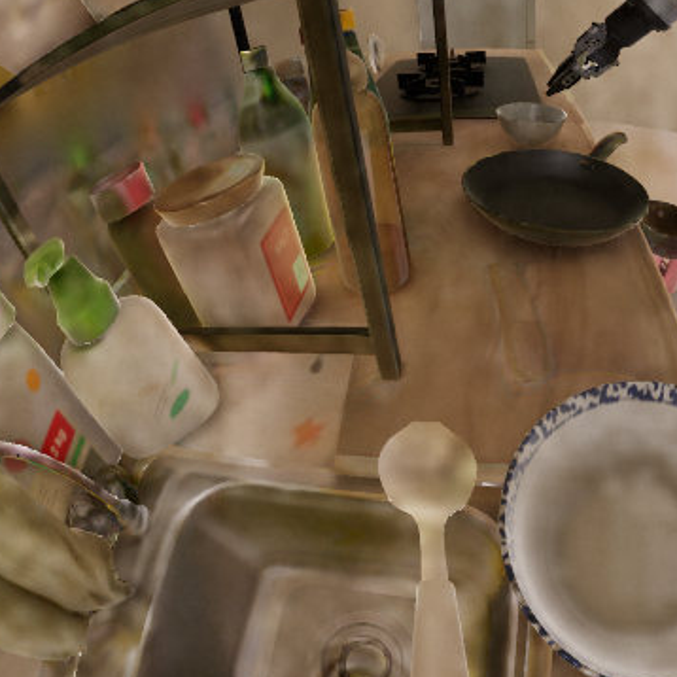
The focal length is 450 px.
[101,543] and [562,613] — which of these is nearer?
[562,613]

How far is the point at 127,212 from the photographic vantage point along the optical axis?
1.170 ft

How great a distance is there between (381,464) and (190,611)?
31.1cm

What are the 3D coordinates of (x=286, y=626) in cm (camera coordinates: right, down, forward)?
(-6.7, 29.5, 40.4)

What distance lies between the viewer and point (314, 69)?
19.3 centimetres

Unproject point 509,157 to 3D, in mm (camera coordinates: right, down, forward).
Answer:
(212, -243, 531)

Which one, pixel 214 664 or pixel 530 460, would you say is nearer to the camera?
pixel 530 460

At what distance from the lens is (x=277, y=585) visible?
439 mm

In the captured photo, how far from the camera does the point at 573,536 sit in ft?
0.726

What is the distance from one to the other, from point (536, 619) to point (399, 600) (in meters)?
0.282

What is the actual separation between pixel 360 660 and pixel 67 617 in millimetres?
300

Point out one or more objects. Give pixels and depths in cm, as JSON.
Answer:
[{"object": "white bowl", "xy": [623, 577], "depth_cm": 19.4}, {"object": "white dish soap bottle", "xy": [123, 337], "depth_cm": 29.4}, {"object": "big jar", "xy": [203, 241], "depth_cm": 33.4}]

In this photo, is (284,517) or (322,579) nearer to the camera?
(284,517)

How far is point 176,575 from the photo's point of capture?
324mm

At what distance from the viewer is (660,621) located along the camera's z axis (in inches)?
6.59

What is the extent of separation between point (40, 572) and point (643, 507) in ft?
1.215

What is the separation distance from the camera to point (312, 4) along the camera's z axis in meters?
0.169

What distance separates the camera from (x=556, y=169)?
52.1cm
